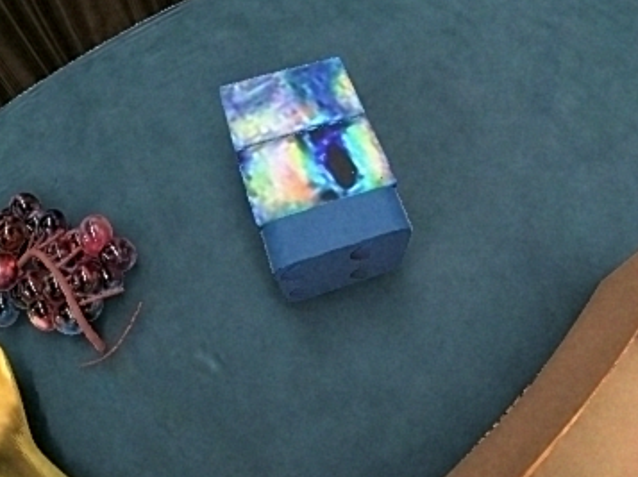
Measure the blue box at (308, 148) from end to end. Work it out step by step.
Physical span ≈ 10.8 cm
Edges: (282, 69), (353, 283)
Span in pixels = √((353 − 282)² + (283 − 69)²) = 225 px
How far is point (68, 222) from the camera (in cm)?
24.4
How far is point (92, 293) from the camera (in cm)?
20.8
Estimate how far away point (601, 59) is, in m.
0.331
